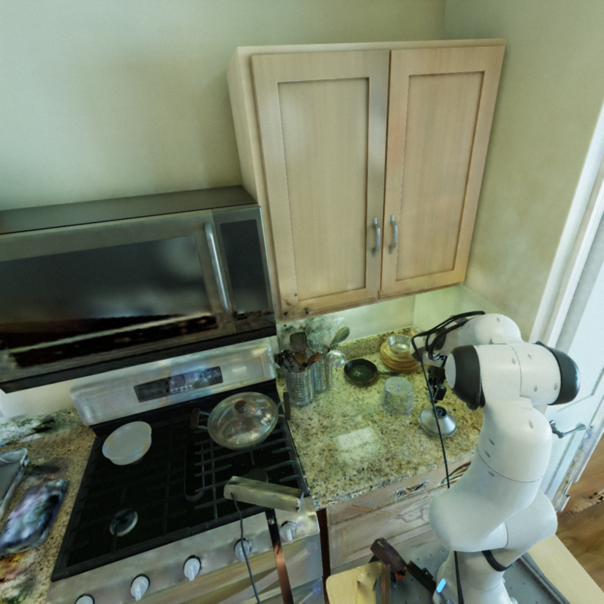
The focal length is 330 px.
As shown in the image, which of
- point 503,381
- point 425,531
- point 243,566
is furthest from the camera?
point 425,531

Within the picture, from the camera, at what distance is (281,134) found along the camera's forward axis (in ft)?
2.831

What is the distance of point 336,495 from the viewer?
1090 millimetres

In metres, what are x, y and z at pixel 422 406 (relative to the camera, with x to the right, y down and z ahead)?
(0.505, 0.440, 1.388)

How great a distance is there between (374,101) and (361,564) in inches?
66.72

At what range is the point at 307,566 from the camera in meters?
1.119

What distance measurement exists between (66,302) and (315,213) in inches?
27.64

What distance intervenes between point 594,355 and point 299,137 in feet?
4.120

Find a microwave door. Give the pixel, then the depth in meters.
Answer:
(170,257), 0.848 meters

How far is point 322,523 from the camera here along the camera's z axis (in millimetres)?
1182

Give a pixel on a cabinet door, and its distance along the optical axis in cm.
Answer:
[430, 193], 107.3 cm

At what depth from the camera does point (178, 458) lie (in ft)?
3.982

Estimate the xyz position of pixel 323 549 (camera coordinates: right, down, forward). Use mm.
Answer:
(84, 946, 1266)

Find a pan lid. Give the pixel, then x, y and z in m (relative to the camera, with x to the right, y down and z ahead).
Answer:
(238, 431), at (-0.229, 0.467, 1.193)

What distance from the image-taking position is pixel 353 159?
0.954 meters

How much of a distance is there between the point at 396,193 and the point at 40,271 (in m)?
0.979

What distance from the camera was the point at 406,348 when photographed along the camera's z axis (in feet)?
5.288

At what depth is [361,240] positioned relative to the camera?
107.7 centimetres

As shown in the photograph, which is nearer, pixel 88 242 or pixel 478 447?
pixel 478 447

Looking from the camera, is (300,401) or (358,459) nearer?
(358,459)

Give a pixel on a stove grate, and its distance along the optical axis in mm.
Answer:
[61,566], 945 mm
